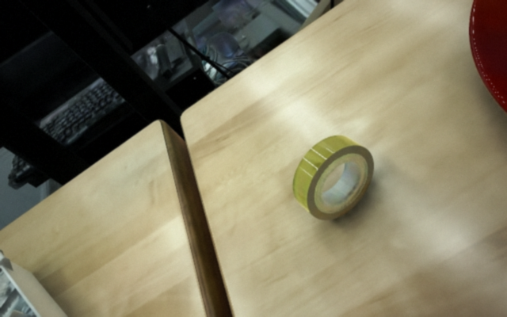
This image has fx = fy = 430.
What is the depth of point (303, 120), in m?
0.304
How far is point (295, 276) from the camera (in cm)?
23.7
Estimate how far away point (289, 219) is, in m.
0.261
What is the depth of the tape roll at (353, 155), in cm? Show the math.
True size ≈ 4.4 cm
Edge pixels: (309, 212), (356, 141)
Size in pixels = sqrt((356 - 309)^2 + (212 - 141)^2) = 85 px
Distance = focal length * true size / size in pixels = 430 * 4.4 / 85 = 22.3 cm
